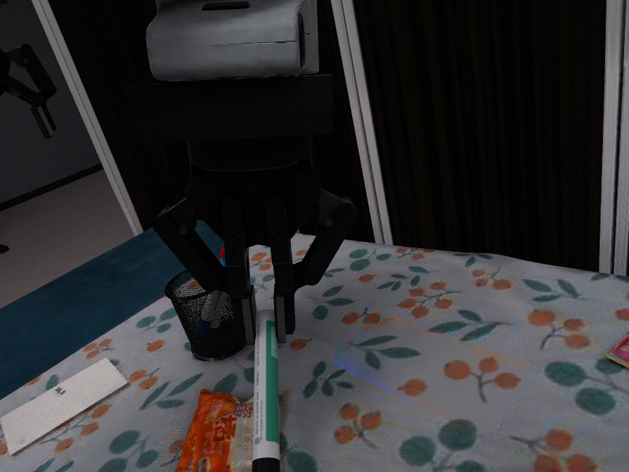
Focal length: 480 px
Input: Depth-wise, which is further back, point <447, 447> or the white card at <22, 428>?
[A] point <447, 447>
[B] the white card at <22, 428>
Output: [B] the white card at <22, 428>
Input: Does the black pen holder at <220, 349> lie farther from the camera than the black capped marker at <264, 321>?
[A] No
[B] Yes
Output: [B] Yes
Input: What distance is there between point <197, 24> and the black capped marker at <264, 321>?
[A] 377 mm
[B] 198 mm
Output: [B] 198 mm
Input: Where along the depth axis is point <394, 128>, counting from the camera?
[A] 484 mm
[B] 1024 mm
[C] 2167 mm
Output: [B] 1024 mm
